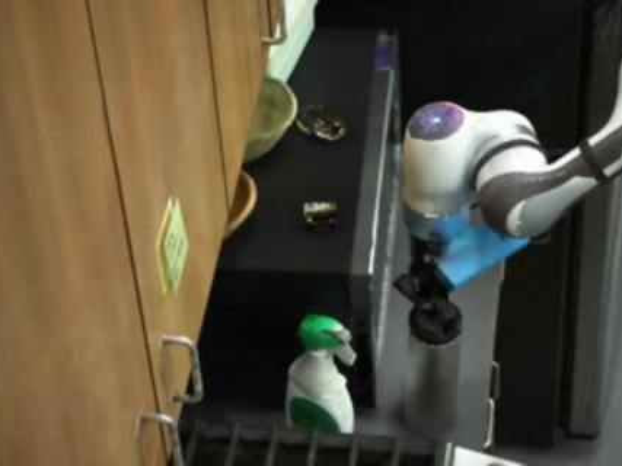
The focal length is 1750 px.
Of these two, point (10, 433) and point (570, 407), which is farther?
point (570, 407)

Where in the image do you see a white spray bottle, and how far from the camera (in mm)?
[313, 407], 2489 mm

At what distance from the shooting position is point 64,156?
1.457 metres

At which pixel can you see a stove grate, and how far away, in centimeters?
[410, 450], 246.9 centimeters

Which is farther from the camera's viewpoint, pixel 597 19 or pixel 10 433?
pixel 597 19

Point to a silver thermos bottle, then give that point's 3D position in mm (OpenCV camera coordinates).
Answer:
[433,360], at (172, 180, 2469)

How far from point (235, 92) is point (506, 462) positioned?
68.1cm

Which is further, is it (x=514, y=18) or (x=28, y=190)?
(x=514, y=18)

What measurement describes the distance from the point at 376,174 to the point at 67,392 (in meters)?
1.097

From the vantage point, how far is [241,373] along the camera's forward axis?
257.8 cm

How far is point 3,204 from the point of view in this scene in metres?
1.300

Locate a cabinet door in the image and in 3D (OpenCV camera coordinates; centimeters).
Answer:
(163, 57), at (-15.1, -18.0, 179.8)

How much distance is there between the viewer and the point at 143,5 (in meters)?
1.695

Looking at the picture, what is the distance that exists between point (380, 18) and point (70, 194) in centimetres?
145.4

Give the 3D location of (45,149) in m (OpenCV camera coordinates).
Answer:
(-0.212, -0.067, 1.401)

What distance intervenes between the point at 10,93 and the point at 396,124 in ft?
5.307

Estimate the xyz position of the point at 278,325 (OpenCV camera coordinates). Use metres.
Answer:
(-0.046, 0.132, 2.494)

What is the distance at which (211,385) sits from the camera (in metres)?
2.604

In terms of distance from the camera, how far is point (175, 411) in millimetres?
1968

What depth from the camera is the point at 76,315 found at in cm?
152.6

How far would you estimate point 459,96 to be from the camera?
9.707 feet
